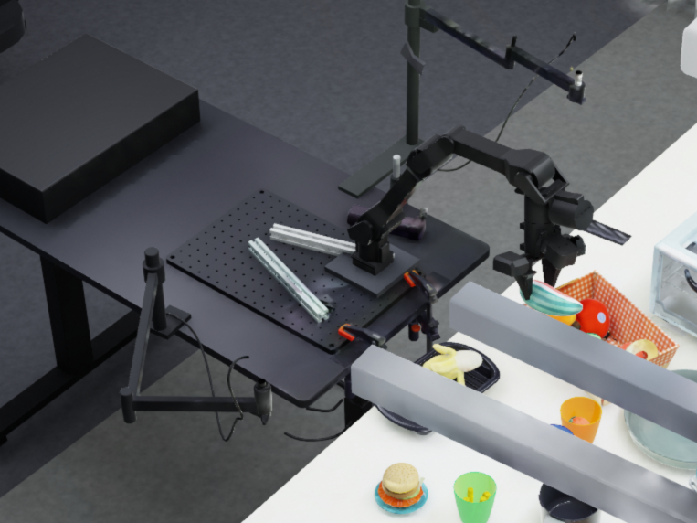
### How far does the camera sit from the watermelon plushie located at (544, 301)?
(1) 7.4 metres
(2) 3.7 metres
2

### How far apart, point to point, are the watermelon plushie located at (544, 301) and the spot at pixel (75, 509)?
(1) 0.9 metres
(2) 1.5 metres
2

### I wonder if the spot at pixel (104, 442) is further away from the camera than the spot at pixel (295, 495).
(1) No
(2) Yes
2

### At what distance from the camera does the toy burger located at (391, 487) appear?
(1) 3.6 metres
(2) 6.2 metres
1

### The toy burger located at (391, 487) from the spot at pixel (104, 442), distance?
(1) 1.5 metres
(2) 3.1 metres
1

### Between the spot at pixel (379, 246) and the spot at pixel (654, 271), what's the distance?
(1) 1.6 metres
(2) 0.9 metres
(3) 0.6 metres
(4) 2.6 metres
3

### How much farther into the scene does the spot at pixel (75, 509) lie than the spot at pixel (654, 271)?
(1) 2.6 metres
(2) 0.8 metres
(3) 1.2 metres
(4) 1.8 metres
2

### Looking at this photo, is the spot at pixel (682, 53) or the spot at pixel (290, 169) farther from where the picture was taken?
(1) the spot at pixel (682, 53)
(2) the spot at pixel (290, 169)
2

